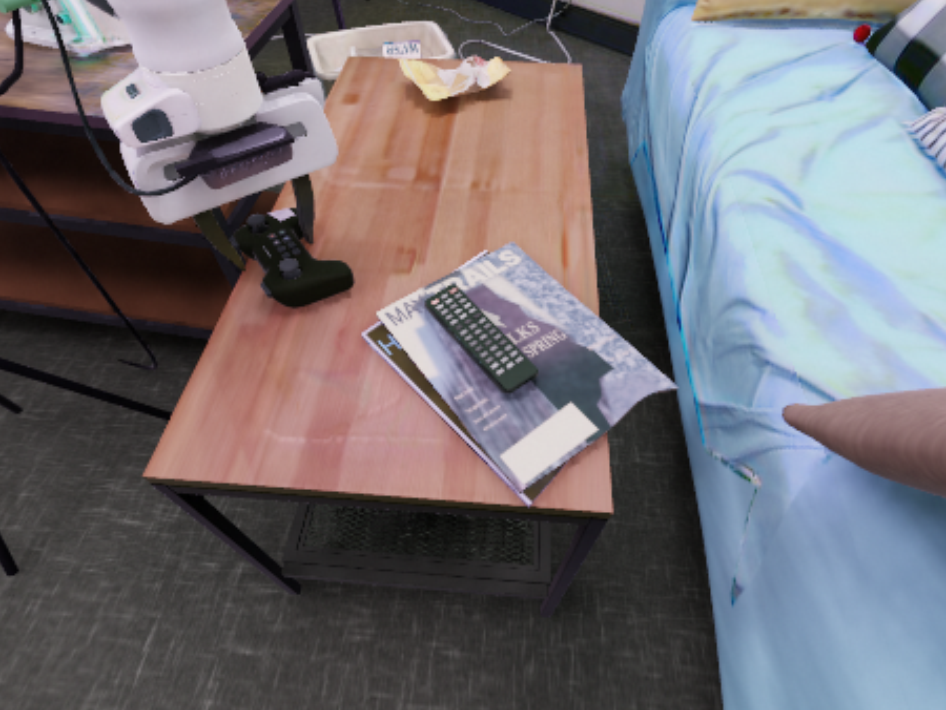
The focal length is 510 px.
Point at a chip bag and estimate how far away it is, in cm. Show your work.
Location: (463, 76)
Opposite edges: (412, 80), (506, 77)
Apparent size = sqrt((506 - 412)**2 + (80 - 77)**2) = 94 px
Actual size ~ 16.0 cm
Distance from the camera = focal length * actual size / apparent size = 510 * 16.0 / 94 = 86.8 cm
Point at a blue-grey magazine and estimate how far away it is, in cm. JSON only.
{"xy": [560, 404], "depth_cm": 51.9}
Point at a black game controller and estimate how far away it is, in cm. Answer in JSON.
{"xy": [299, 282], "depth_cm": 58.0}
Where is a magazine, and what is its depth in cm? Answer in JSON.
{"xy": [417, 381], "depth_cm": 54.1}
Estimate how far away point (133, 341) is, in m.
1.195
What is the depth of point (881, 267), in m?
0.654
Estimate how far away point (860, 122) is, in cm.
85.7
